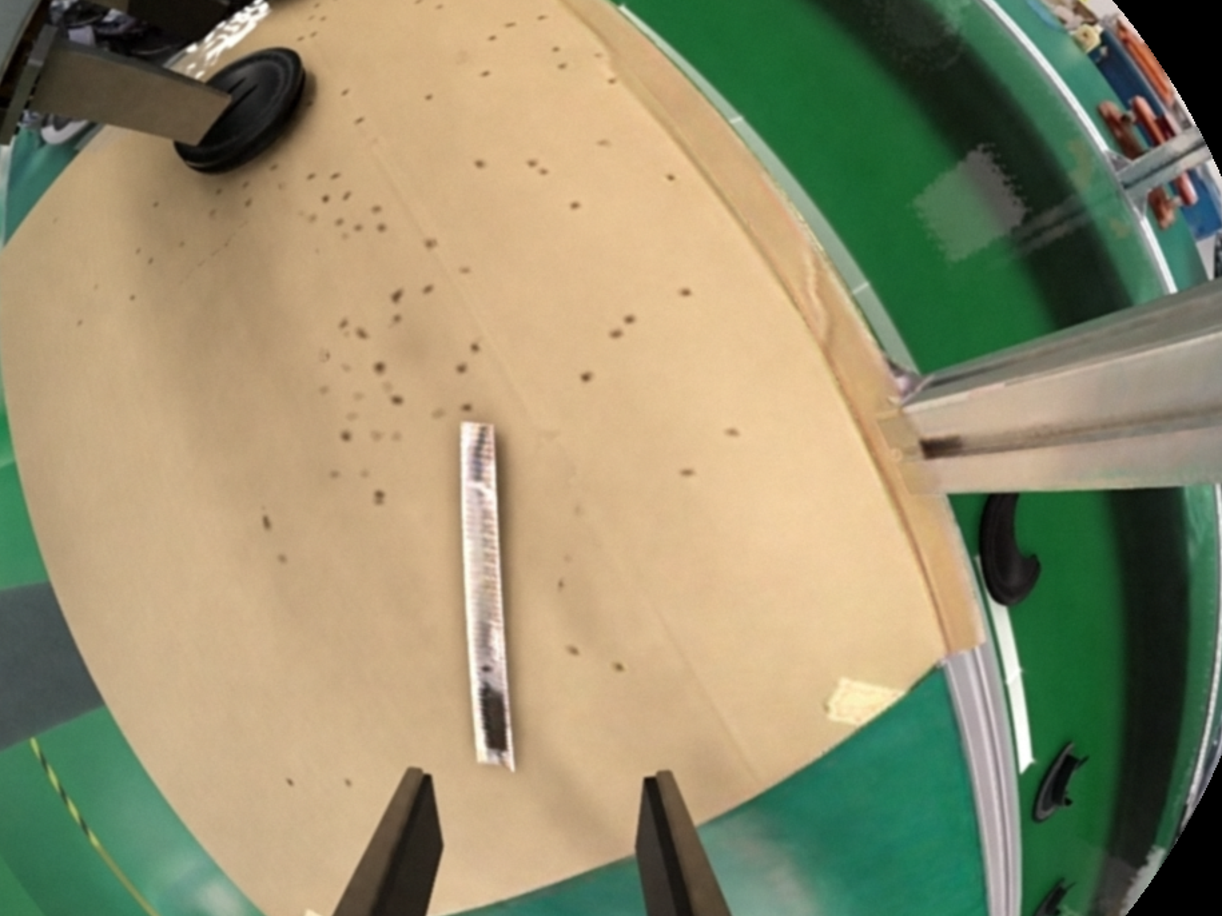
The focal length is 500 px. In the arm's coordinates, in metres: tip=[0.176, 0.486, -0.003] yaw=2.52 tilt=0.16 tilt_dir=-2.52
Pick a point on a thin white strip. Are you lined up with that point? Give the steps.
Thin white strip: pixel (484, 568)
Spot straight below the gripper: (535, 700)
Gap right in the image ≈ -0.019 m
Gap up in the image ≈ 0.057 m
Image right, in the arm's axes = (cos(yaw), sin(yaw)) = (cos(2.52), sin(2.52)) = (-0.813, 0.582)
Image up, in the arm's axes = (-sin(yaw), cos(yaw)) = (-0.582, -0.813)
Move = gap right × image right + gap up × image up = -0.019 × (-0.813, 0.582) + 0.057 × (-0.582, -0.813) = (-0.018, -0.057) m
New position = tip + move = (0.176, 0.486) + (-0.018, -0.057) = (0.158, 0.429) m
Distance to move = √((-0.018)² + (-0.057)²) = 0.060 m
Lined up (within 0.02 m)? 0.060 ≥ 0.02, so no
